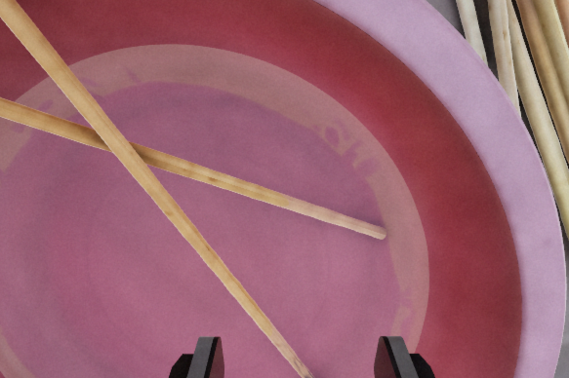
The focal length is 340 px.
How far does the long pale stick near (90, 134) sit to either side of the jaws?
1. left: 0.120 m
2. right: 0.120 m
1
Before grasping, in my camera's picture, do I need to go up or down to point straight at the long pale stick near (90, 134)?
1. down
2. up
2
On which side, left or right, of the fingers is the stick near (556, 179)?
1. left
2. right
2
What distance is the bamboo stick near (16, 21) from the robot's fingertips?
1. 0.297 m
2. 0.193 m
2
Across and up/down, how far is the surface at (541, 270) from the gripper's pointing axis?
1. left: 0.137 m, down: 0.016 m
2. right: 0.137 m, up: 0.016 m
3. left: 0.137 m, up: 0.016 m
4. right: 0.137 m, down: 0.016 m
4
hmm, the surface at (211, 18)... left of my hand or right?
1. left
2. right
1
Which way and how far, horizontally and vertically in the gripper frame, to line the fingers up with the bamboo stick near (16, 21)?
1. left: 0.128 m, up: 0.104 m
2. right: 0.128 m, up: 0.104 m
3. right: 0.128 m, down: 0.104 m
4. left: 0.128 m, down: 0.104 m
1
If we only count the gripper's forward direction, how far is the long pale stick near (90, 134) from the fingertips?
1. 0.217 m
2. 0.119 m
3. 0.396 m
2
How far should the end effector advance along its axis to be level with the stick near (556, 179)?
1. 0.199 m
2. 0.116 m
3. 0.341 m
1
